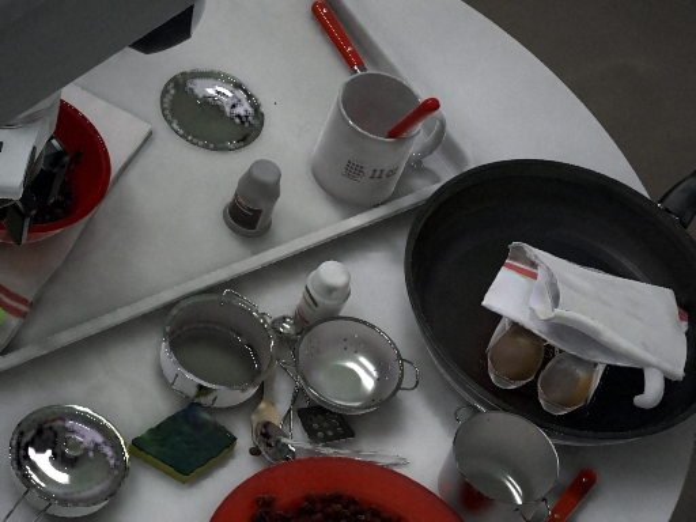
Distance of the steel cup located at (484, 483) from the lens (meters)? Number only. 2.39
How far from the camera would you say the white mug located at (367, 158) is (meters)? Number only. 2.48
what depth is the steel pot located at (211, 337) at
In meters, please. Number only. 2.40
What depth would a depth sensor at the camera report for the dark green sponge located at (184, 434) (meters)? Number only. 2.31
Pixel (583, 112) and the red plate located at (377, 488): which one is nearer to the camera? red plate located at (377, 488)
